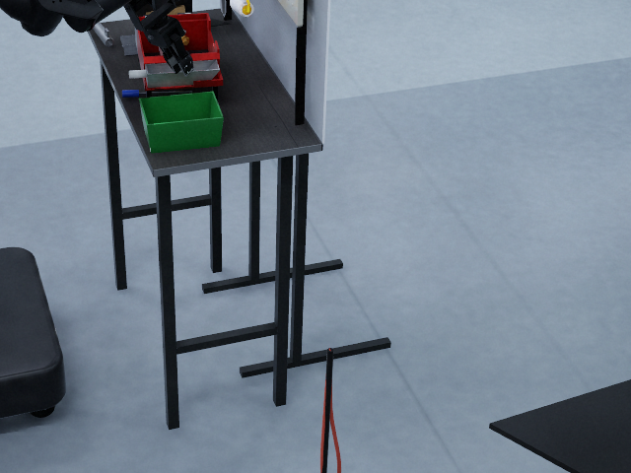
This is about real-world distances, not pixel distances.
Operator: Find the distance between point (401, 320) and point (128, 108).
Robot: Straight line: 1.16 metres.
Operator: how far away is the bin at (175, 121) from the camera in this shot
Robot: It's roughly 2.89 metres from the lens.
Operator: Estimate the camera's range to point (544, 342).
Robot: Maybe 3.76 metres.
